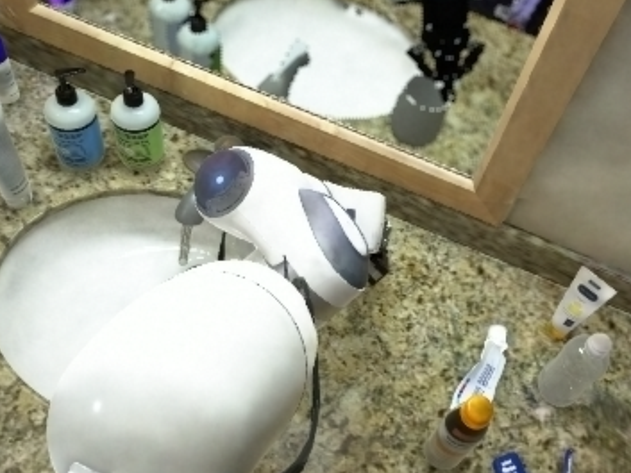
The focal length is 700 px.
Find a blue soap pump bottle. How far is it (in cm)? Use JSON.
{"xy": [70, 149], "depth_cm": 101.4}
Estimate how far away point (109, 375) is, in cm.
29.9
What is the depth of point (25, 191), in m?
0.993
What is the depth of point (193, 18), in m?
0.973
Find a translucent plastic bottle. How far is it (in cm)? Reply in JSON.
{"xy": [583, 373], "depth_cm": 89.7}
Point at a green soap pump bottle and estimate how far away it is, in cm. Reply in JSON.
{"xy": [136, 150], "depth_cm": 103.9}
